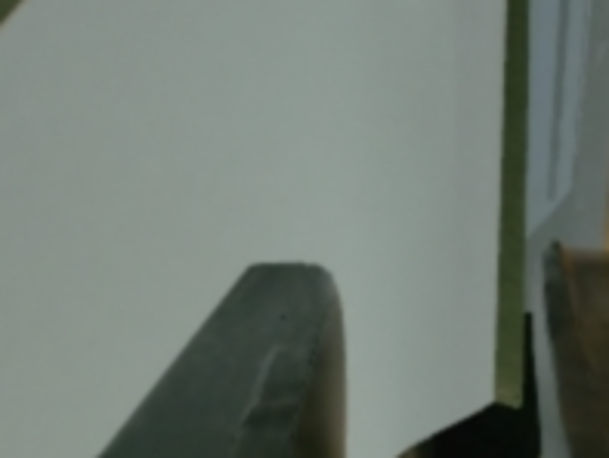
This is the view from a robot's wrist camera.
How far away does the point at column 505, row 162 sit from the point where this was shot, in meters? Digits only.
0.174
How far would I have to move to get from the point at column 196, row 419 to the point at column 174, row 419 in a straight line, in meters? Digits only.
0.001
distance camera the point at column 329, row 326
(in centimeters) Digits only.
13.7
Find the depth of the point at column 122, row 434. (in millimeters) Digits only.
114
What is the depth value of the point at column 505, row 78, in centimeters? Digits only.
16.5
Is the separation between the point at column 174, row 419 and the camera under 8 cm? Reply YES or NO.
NO
